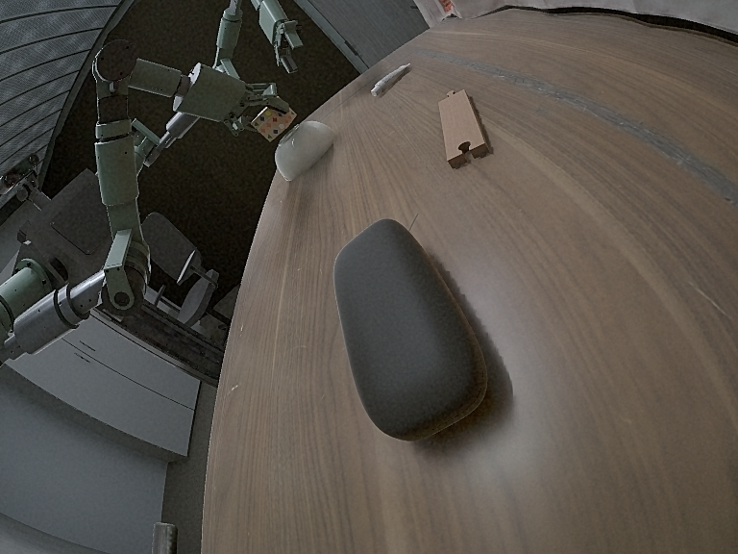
Point (192, 47) lies at a distance from the white bowl at (311, 145) of about 196.2 centimetres.
Between the white bowl at (311, 145) and the black glasses case at (389, 302), the more distant from the lens is the white bowl.
By my estimate, the wooden puzzle cube at (270, 130) is 55.7 centimetres from the camera.
The wooden puzzle cube at (270, 130) lies at a distance from the black glasses case at (389, 302) of about 52.7 centimetres.
Point (627, 506) has a depth from the camera of 7.5 centimetres.
Relative to the camera, point (466, 533) sits at a depth of 11.1 centimetres.
